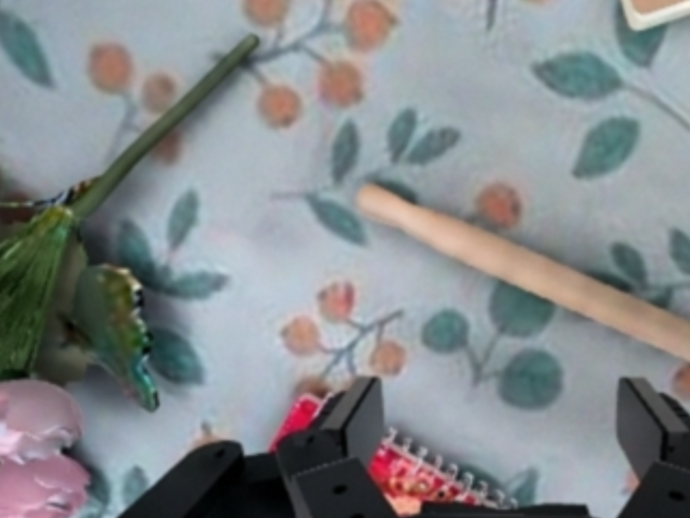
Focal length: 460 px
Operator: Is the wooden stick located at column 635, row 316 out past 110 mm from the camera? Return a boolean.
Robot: true
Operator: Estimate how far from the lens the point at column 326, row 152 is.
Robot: ~225 mm
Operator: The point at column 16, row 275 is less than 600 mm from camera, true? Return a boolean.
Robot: true
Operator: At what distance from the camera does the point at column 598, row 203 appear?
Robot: ~189 mm
